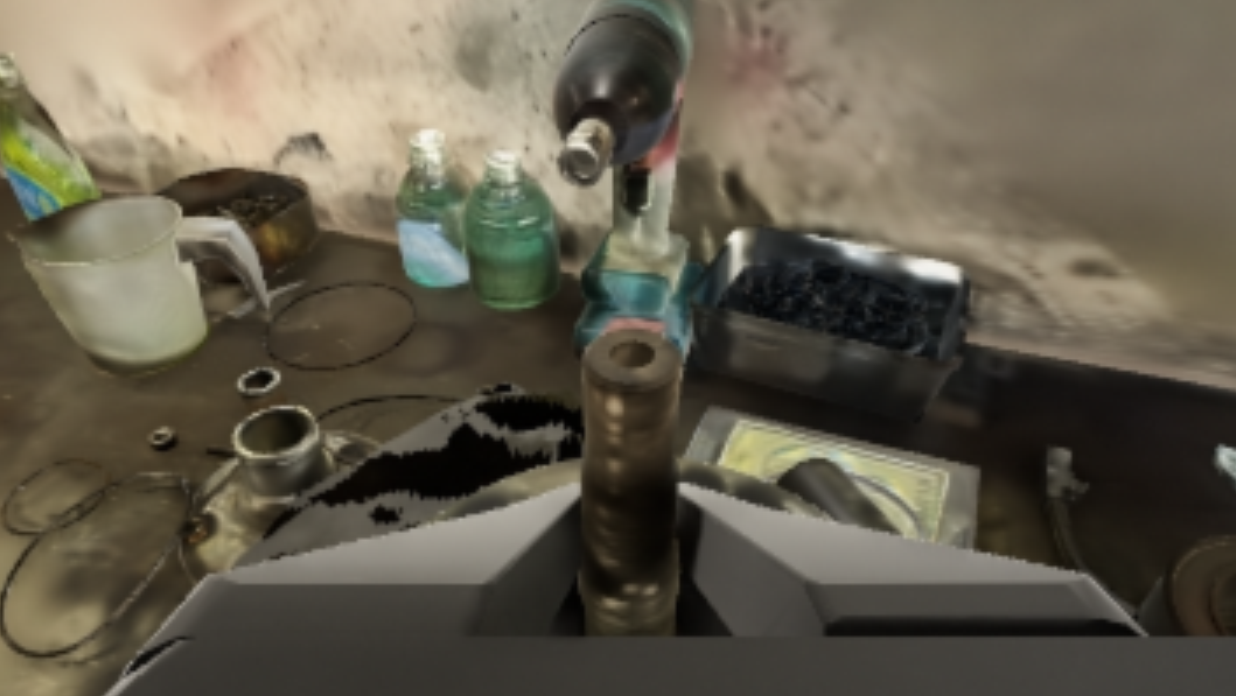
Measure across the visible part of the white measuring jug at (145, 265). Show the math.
Actual size ~ 11.3 cm
Endpoints: (104, 196), (196, 349)
Apparent size = sqrt((196 - 104)**2 + (349 - 196)**2) = 179 px
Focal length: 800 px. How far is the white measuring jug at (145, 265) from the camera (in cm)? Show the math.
Distance from the camera = focal length * actual size / apparent size = 800 * 11.3 / 179 = 50.5 cm
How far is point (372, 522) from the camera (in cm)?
33.0
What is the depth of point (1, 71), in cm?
53.8
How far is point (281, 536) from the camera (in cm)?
34.8
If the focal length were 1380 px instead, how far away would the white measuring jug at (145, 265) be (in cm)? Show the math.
Distance from the camera = focal length * actual size / apparent size = 1380 * 11.3 / 179 = 87.1 cm
